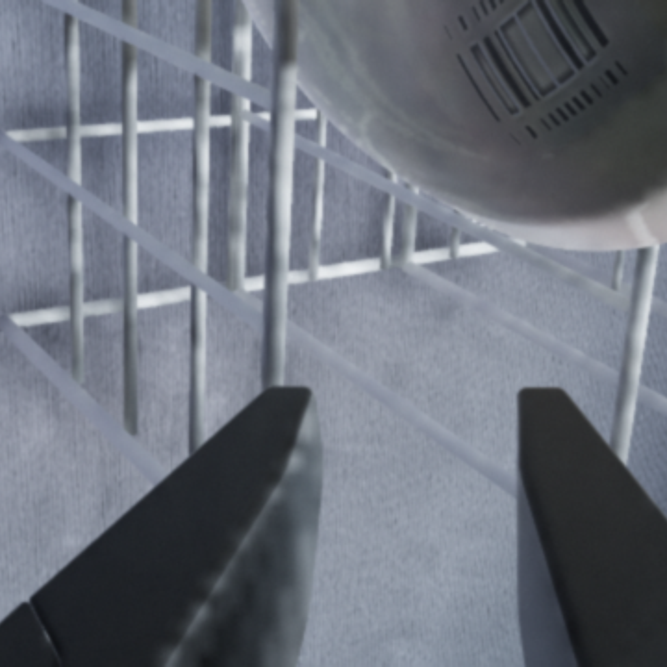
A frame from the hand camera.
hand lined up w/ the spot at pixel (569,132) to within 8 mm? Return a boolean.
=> False
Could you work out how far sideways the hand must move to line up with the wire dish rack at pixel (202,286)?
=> Left by 31 mm.
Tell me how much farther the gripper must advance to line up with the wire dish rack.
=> 50 mm.
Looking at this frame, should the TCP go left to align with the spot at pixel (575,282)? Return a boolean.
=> False
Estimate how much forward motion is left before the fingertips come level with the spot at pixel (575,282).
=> 60 mm.
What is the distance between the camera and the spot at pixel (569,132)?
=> 131 mm.
